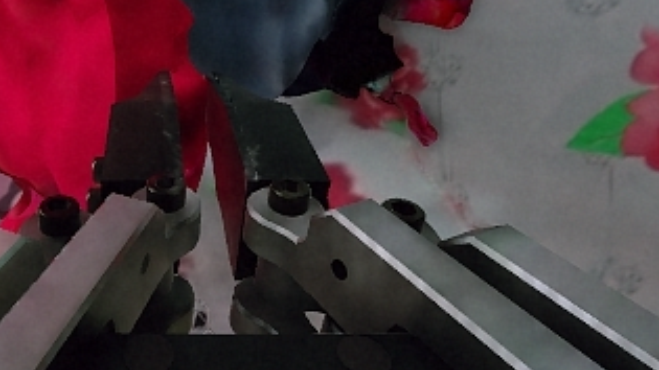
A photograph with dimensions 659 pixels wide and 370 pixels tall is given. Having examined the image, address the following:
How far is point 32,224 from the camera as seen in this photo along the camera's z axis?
2.13 inches

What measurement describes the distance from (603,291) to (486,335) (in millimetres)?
14

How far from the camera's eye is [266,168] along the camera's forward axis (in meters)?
0.08

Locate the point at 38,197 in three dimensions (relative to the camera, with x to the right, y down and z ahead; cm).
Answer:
(-10.0, 0.5, 15.4)

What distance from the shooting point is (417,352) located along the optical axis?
51 millimetres

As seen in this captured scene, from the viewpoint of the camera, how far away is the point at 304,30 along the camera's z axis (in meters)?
0.19

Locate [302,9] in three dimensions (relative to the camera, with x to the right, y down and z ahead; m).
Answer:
(-0.013, -0.063, 0.187)

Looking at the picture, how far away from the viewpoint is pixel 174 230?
0.06m

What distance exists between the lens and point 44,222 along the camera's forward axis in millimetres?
52

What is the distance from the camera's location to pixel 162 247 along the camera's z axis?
0.06 metres

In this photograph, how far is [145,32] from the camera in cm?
11.7

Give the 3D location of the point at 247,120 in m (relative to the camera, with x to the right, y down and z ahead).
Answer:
(-0.016, -0.012, 0.090)

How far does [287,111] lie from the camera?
0.10 meters
